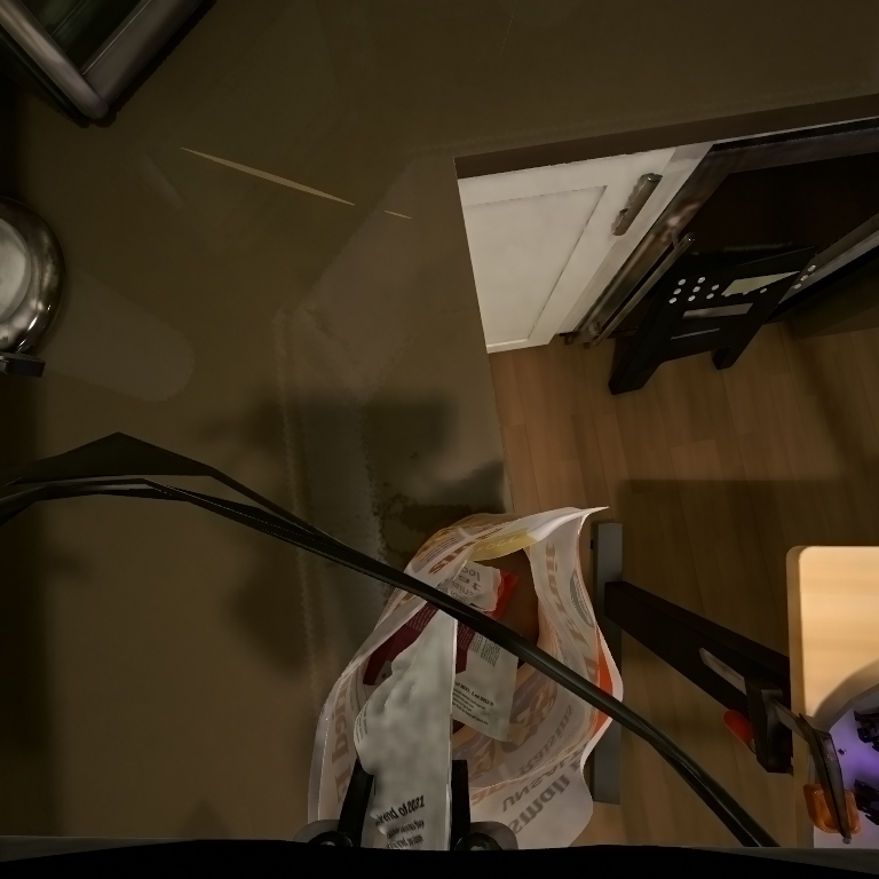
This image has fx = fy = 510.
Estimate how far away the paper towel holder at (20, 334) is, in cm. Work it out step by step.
Physical span ≈ 15.0 cm
Edges: (32, 209), (32, 351)
Span in pixels = 351 - 209 = 142 px
Depth = focal length * physical span / span in pixels = 510 * 15.0 / 142 = 53.9 cm
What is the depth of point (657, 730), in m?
0.116
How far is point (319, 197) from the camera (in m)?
0.538
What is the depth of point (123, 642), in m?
0.483
